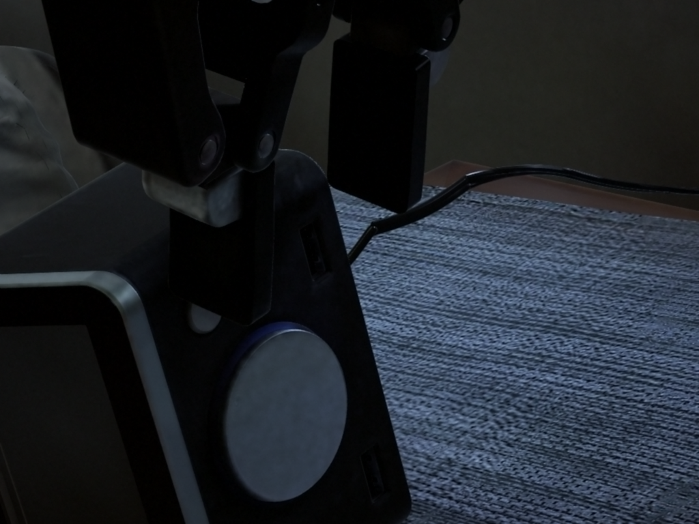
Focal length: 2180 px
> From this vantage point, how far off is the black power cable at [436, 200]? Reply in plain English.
Around 0.590 meters.
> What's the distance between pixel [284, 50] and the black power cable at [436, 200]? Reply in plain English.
Roughly 0.191 meters.
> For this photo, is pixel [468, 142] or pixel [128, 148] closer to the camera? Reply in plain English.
pixel [128, 148]
